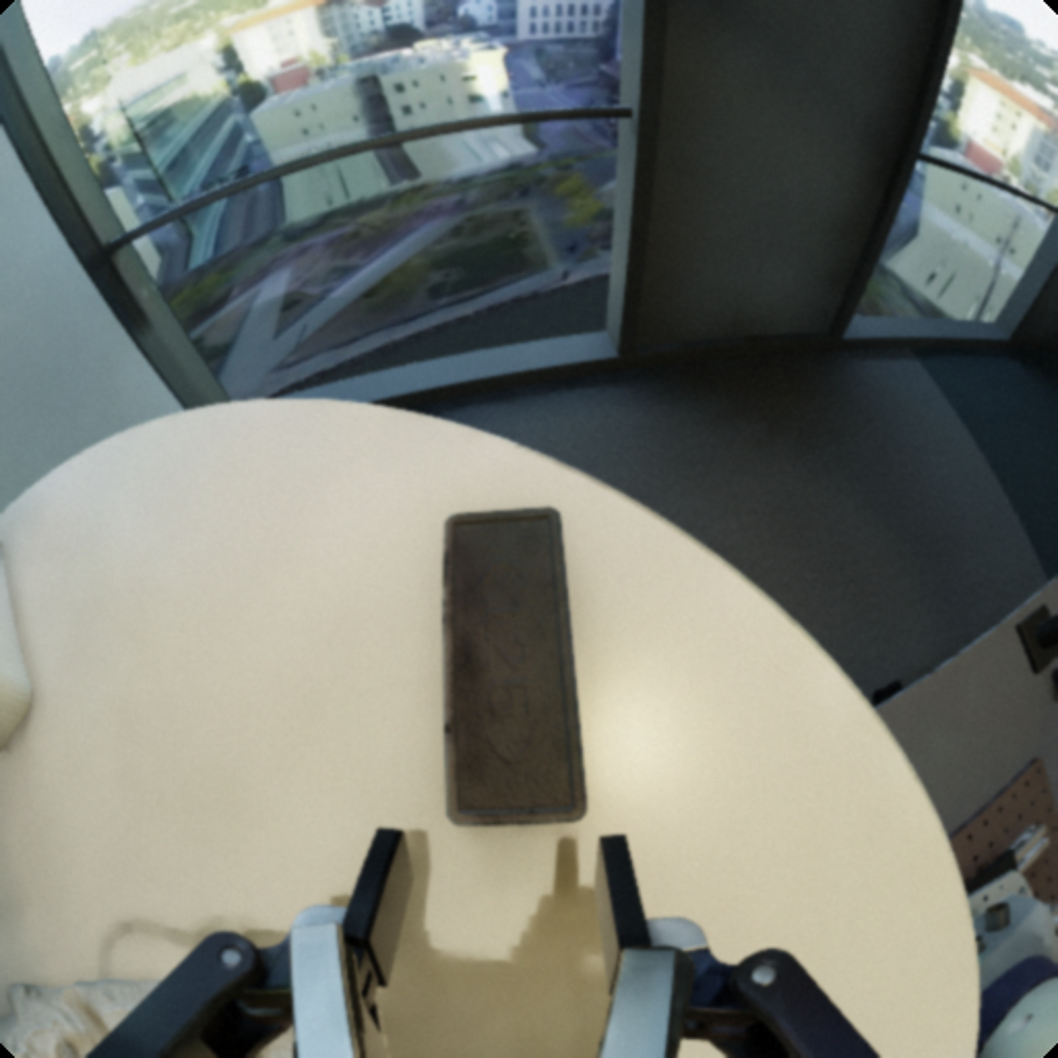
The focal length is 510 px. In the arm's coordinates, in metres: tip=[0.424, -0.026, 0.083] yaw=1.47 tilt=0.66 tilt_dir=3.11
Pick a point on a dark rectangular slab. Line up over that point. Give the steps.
Dark rectangular slab: at (523, 606)
Going straight down, the gripper lands at: (520, 830)
Gap right in the picture ≈ 0.003 m
Gap up in the picture ≈ 0.087 m
Picture right, in the arm's axes = (cos(yaw), sin(yaw)) = (cos(1.47), sin(1.47)) = (0.101, 0.995)
Picture up, in the arm's axes = (-sin(yaw), cos(yaw)) = (-0.995, 0.101)
Move = gap right * picture right + gap up * picture up = 0.003 * (0.101, 0.995) + 0.087 * (-0.995, 0.101) = (-0.086, 0.012) m
Target = tip + move = (0.424, -0.026) + (-0.086, 0.012) = (0.338, -0.014) m
Length of the move = sqrt((-0.086)^2 + 0.012^2) = 0.087 m
Lined up before moving (within 0.02 m)? 0.087 >= 0.02, so no
